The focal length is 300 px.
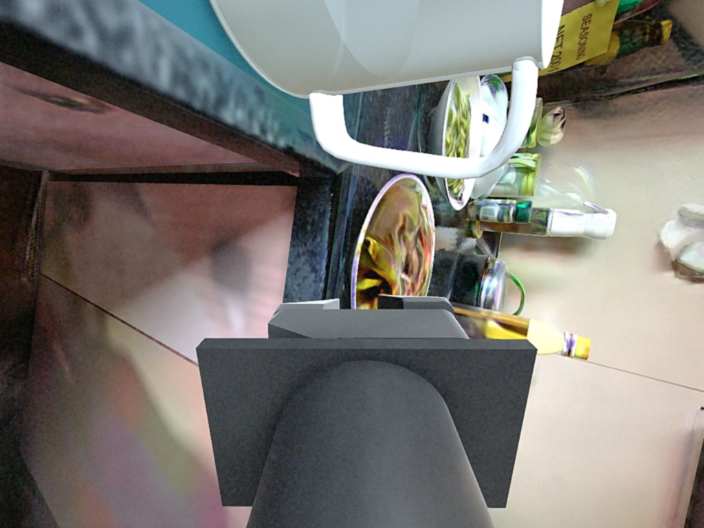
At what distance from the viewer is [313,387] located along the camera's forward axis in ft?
0.28

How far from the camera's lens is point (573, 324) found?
0.62 metres

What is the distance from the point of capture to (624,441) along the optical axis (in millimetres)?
574

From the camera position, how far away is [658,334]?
0.55 meters

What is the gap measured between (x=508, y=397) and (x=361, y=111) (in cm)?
22.9

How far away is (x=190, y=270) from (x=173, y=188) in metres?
0.11

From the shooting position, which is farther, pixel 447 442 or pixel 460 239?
pixel 460 239

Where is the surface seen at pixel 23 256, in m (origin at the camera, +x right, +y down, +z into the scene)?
(-0.692, -0.017, 0.640)

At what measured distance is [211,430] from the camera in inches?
3.92

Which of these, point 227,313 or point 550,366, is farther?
point 550,366

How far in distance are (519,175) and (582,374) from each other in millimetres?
417

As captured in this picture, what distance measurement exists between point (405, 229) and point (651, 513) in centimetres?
75.5

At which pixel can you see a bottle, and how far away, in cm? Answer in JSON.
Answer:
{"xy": [550, 221], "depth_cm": 56.6}

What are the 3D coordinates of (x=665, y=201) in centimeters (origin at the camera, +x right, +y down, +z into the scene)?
(56.7, -11.4, 55.0)

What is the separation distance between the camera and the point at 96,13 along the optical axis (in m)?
0.10

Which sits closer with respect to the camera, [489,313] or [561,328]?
[489,313]

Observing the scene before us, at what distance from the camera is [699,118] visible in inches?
20.80

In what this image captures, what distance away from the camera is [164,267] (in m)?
0.38
